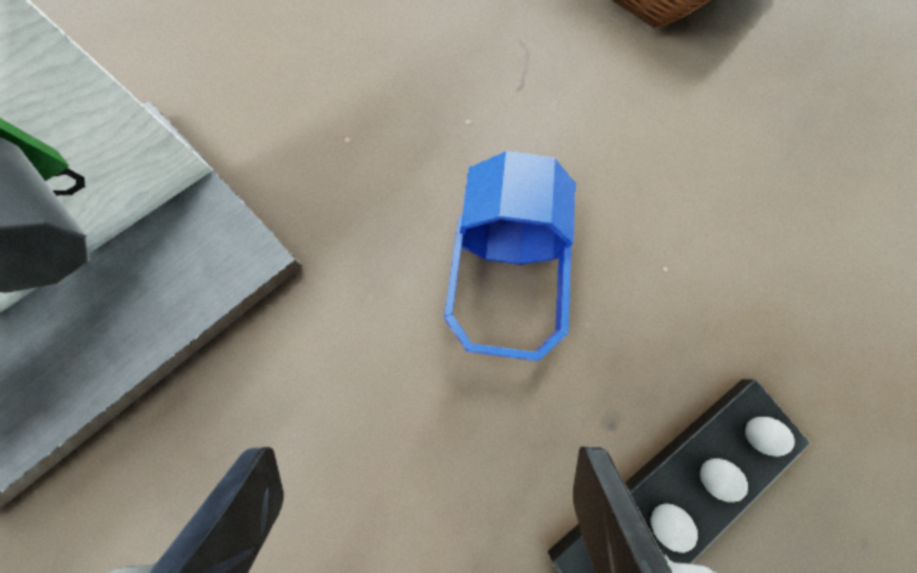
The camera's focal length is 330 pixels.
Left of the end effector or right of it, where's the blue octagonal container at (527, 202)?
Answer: right
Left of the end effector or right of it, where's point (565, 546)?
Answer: right
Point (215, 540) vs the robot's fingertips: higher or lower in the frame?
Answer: lower
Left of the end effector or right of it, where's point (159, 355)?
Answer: left
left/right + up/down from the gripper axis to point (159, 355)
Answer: 6.1 inches to the left and 0.6 inches down
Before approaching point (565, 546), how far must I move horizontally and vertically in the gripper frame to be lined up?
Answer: 2.5 inches to the right and 4.1 inches down
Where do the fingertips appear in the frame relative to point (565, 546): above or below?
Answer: above
